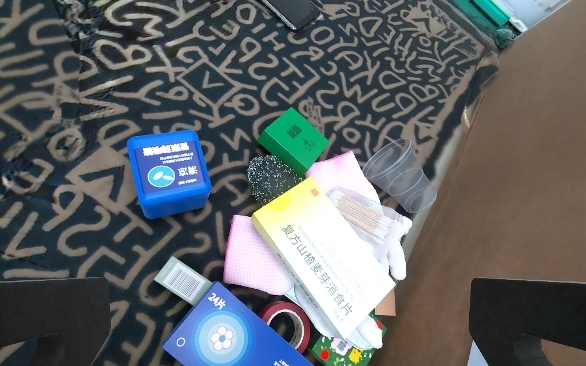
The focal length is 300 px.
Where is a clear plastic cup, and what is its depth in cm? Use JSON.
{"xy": [414, 189], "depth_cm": 32.3}
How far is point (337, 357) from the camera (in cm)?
26.3
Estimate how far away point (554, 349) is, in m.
0.165
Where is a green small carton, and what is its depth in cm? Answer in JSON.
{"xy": [295, 134], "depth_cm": 30.9}
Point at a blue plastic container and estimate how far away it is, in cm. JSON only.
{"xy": [156, 176], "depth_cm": 22.0}
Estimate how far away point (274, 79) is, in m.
0.357
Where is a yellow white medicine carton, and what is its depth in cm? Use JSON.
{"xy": [318, 265], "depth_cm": 23.9}
